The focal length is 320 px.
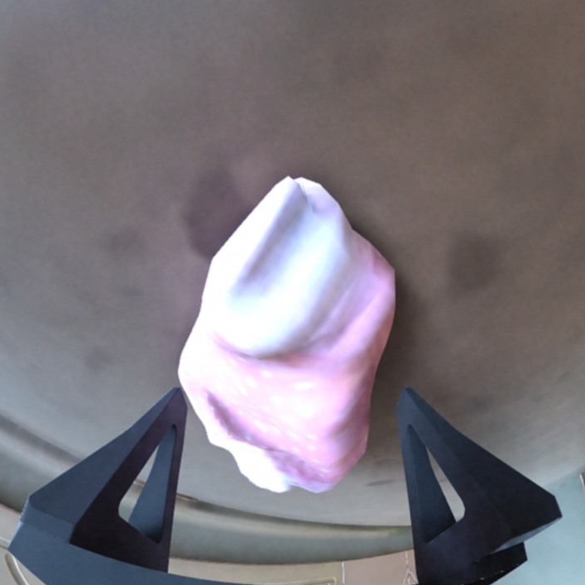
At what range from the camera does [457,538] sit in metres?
0.063

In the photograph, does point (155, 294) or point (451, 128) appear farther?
point (155, 294)

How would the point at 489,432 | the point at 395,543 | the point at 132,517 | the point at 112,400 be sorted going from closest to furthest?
the point at 132,517
the point at 112,400
the point at 489,432
the point at 395,543

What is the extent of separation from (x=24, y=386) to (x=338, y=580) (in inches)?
27.08

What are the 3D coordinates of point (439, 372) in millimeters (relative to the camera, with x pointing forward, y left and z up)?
(153, -78, -42)

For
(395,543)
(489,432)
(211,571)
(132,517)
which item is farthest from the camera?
(395,543)

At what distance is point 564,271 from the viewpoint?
0.346 feet

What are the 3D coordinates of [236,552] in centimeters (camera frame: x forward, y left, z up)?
(39.8, 9.3, -42.7)

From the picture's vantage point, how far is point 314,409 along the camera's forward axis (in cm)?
9.5

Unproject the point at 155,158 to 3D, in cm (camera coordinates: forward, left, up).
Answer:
(7.9, 3.9, 3.8)

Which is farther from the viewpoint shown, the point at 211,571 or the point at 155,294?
the point at 211,571

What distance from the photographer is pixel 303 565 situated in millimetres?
444

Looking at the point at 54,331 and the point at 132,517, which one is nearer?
the point at 132,517

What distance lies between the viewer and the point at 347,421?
3.98 inches

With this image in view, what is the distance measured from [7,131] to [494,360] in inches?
9.33

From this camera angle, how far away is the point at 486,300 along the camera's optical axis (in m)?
0.117

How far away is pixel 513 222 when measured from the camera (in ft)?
0.299

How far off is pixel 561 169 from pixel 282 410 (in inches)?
5.01

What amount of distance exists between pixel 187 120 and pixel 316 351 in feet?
0.226

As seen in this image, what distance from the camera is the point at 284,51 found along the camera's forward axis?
61 mm

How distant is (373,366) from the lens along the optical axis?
96mm

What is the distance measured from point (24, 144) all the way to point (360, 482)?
1.284 feet

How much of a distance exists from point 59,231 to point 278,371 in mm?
92
